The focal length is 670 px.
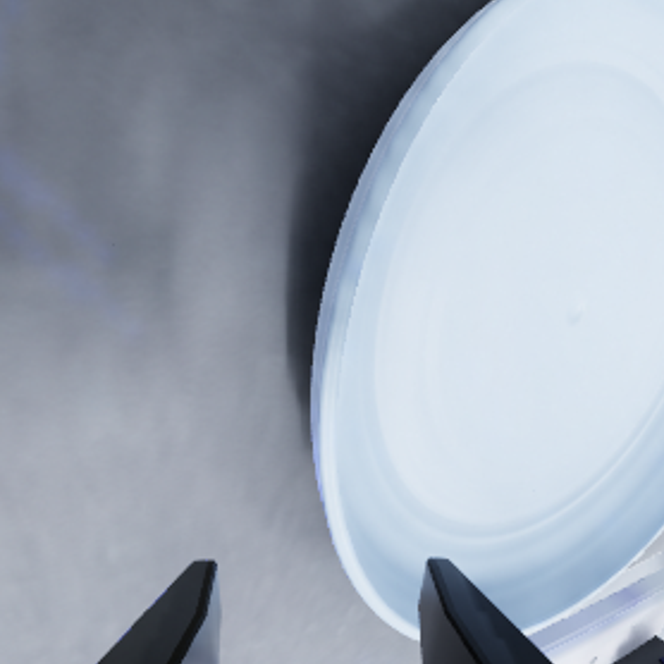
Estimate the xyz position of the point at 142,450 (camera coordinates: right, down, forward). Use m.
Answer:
(-0.039, 0.024, 0.132)

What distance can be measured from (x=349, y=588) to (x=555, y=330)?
0.094 meters

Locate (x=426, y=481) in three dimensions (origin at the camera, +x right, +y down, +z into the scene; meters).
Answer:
(0.026, 0.039, 0.175)

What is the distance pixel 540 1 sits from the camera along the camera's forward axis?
0.129 m

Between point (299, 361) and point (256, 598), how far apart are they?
2.58 inches

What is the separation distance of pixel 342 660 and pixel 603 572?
9.8 centimetres

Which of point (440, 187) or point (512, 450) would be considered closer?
point (440, 187)

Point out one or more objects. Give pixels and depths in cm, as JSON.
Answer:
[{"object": "blue plate", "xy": [612, 144], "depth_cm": 17.0}]

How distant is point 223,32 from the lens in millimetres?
113

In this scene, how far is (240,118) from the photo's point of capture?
0.121 m

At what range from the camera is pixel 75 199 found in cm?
10.9

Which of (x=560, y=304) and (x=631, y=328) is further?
(x=631, y=328)

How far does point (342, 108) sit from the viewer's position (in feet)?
0.430

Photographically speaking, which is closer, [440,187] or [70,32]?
[70,32]

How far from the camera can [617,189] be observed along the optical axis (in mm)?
177

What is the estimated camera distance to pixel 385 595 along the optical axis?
0.152 meters

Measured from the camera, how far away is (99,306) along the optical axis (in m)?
0.118

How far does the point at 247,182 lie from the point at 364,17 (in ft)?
0.138
